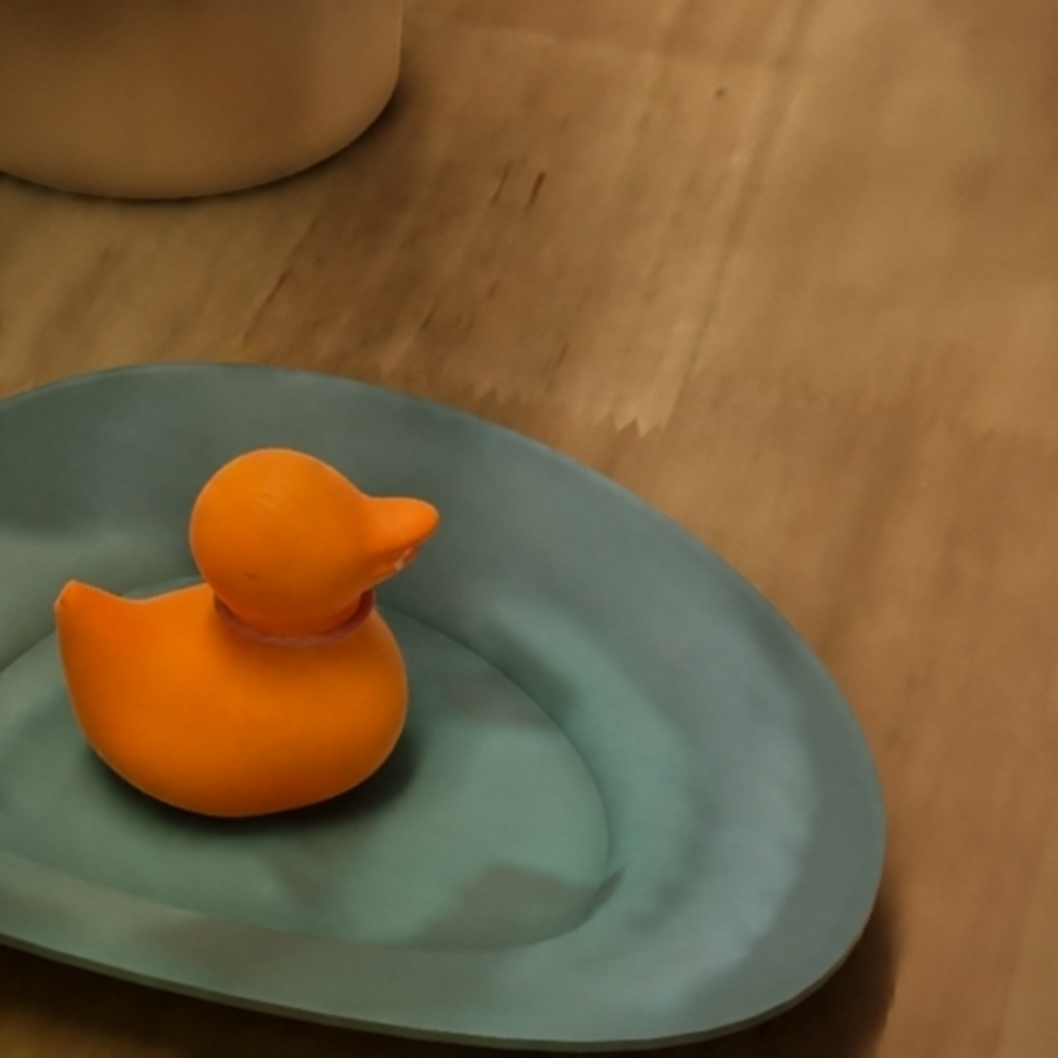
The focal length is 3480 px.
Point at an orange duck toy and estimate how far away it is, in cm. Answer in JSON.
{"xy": [296, 614], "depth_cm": 47.0}
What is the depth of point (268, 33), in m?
0.591
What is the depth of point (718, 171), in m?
0.624
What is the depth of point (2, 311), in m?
0.581
